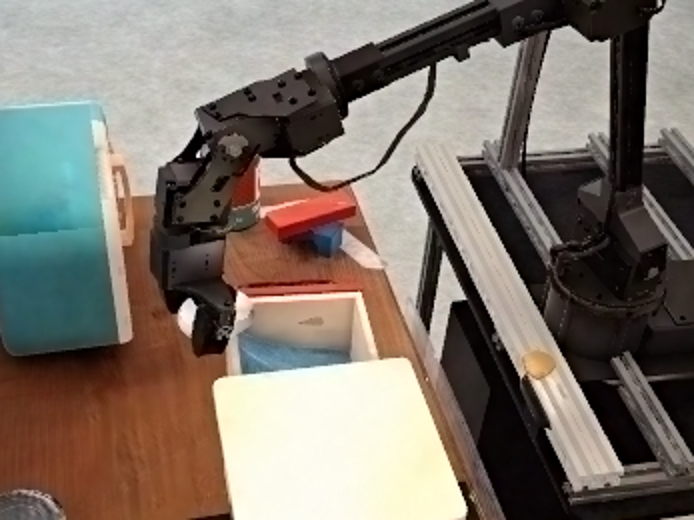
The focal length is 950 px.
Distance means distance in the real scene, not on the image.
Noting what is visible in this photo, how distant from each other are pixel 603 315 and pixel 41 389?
1.581 ft

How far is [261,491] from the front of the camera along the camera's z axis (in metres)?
0.602

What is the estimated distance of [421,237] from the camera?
2.102 meters

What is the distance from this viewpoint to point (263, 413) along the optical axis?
654 millimetres

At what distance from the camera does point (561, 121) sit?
2534 mm

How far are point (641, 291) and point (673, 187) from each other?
0.377 metres

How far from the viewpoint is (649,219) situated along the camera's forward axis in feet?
2.593

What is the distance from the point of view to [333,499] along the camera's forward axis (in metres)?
0.601

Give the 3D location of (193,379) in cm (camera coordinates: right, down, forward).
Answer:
(-13.3, 10.3, 81.4)

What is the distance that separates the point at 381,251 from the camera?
2054 millimetres

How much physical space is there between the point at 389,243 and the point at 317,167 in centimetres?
32.6

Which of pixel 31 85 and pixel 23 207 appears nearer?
pixel 23 207

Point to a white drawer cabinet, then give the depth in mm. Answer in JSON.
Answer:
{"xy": [317, 513], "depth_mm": 591}

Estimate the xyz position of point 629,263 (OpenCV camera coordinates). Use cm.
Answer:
(23.3, 0.3, 80.2)

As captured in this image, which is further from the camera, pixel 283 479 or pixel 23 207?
pixel 23 207

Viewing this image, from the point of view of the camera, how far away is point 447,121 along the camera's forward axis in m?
2.497

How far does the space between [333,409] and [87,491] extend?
20.9 centimetres

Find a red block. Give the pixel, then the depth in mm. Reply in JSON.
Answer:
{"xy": [315, 213], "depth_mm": 945}
